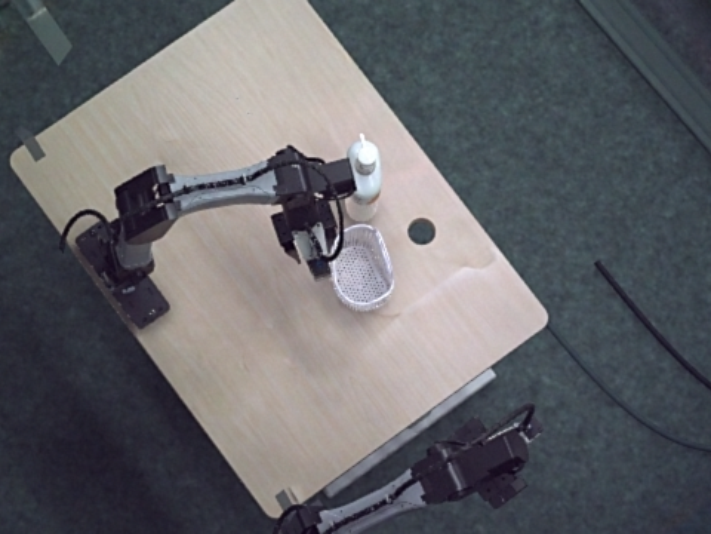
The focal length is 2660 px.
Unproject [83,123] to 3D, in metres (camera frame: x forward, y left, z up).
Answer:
(4.689, 0.480, 0.252)

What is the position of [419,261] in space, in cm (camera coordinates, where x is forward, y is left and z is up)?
(465.7, -11.3, 0.9)

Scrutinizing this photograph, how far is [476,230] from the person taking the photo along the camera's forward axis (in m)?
4.67

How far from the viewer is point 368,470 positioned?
17.024ft

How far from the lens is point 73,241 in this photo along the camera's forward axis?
463.6cm

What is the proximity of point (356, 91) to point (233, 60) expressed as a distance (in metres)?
0.23

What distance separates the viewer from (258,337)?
4.61 metres

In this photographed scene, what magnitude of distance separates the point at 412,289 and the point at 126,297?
1.634ft

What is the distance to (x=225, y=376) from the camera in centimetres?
459.0

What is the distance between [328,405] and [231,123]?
21.01 inches

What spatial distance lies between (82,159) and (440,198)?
635 millimetres

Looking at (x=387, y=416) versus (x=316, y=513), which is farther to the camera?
(x=387, y=416)

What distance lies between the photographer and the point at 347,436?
4574 mm

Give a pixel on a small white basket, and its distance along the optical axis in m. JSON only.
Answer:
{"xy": [372, 304], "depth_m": 4.572}

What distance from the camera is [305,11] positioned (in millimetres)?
4760

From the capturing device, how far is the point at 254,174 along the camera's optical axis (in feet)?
13.85

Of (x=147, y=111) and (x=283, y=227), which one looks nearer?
(x=283, y=227)

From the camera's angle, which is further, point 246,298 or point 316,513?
point 246,298
